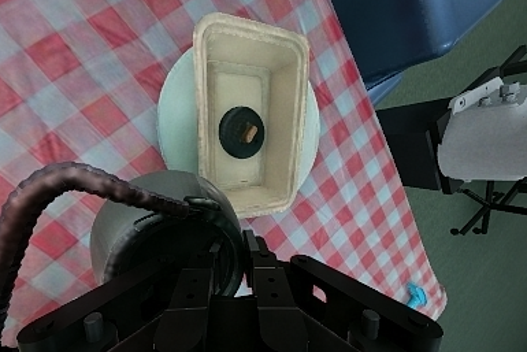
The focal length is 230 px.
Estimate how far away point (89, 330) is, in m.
0.07
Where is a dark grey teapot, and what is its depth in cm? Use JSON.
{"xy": [177, 219], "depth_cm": 11.6}
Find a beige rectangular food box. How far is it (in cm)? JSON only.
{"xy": [281, 74], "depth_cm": 25.6}
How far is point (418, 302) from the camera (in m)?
0.49
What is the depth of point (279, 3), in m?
0.27
